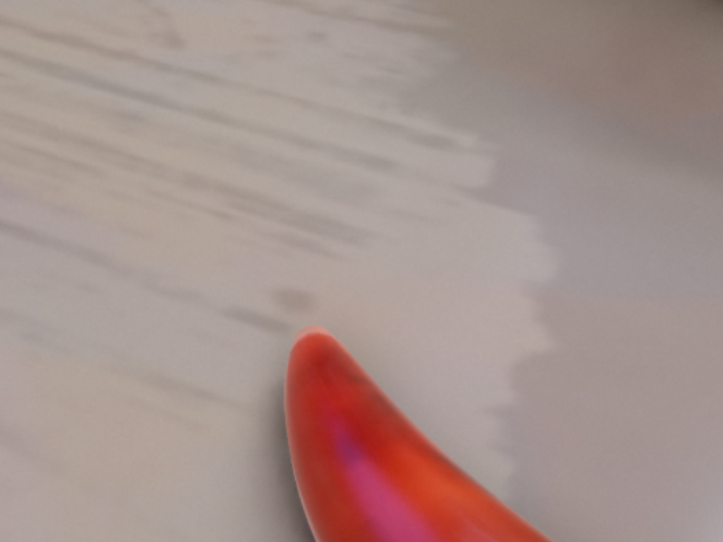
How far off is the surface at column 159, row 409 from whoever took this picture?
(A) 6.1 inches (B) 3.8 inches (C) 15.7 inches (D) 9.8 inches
D

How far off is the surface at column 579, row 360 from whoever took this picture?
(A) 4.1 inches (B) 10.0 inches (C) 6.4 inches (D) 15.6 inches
B

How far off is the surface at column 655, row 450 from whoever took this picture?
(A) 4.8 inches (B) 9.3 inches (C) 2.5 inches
B

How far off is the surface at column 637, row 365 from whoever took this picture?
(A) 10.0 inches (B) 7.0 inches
A

